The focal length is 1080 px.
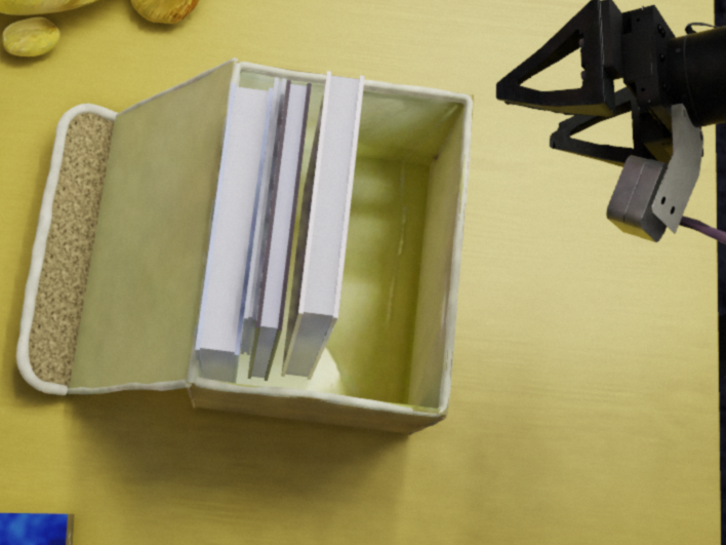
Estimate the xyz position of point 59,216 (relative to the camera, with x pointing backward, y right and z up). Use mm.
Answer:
(-927, -264, 49)

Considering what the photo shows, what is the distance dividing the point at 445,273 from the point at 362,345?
0.143m

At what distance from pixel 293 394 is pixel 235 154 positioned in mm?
178

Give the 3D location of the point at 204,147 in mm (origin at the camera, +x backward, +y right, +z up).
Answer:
(-831, -123, 97)

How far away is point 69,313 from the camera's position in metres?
0.923

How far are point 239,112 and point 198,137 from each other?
84 millimetres

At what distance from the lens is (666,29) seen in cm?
66.3

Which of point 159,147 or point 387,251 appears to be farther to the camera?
point 387,251

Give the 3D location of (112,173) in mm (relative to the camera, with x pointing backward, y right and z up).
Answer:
(-948, -223, 88)

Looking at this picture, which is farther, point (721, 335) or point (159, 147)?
point (721, 335)

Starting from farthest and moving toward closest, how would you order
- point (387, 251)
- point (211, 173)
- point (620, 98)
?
point (387, 251)
point (211, 173)
point (620, 98)

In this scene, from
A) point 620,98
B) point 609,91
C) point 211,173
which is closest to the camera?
point 609,91

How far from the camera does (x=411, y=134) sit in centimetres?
93.5

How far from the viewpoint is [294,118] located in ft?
2.467

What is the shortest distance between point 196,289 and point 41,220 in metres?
0.205

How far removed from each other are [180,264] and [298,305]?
0.144 m

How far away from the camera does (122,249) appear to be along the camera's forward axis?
0.897m

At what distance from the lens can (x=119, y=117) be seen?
964mm

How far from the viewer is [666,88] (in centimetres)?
63.4

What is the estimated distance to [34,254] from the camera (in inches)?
35.68

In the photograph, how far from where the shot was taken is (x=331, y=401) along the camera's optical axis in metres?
0.786

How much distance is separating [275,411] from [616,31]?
1.383ft

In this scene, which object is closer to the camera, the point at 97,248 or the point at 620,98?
the point at 620,98
